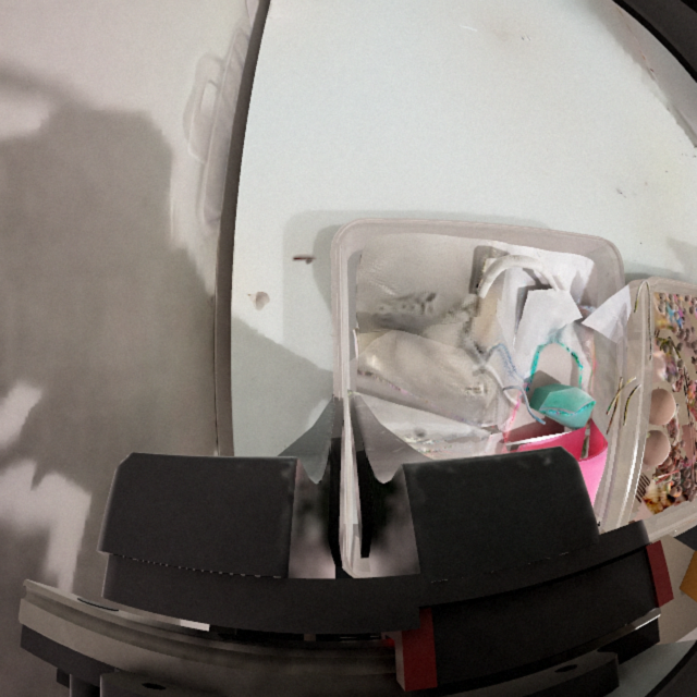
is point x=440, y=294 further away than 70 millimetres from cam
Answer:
yes
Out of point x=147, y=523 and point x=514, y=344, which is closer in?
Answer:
point x=147, y=523
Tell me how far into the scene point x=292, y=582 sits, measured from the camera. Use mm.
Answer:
25
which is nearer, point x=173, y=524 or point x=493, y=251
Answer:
point x=173, y=524
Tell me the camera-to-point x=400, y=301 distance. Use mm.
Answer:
143
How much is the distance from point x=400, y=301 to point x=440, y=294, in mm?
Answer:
17
